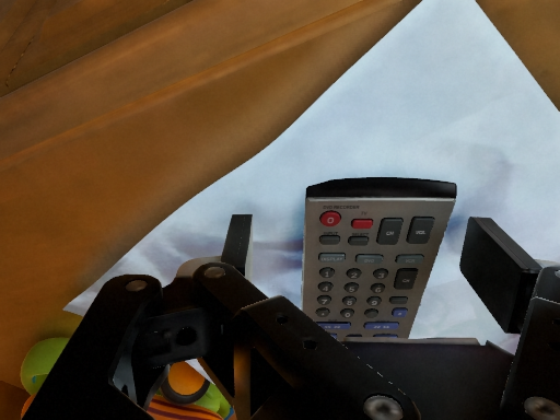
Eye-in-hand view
1. State the distance between the gripper fingertips and the surface at 212,246. Use a full sentence.
The gap from the gripper tips to the surface at 212,246 is around 2.2 in.
2. Quick one: in the hand's frame, is the surface at 30,41 up or down from the tool line, and how far? Use a full sentence.
In the gripper's frame, the surface at 30,41 sits relative to its pointing line, up or down, at 2.4 in up.
3. Describe the move, relative to the hand, that would put the fingertips at the surface at 39,371. Use a full sentence.
Expressed in the hand's own frame, the displacement to the surface at 39,371 is 6.1 in left, 4.1 in down and 1.7 in forward.
4. Is the tool tip left of the surface at 30,41?
nope
5. Suppose you drive the end effector forward by 1.1 in. Would you still come up short of the surface at 30,41?
yep
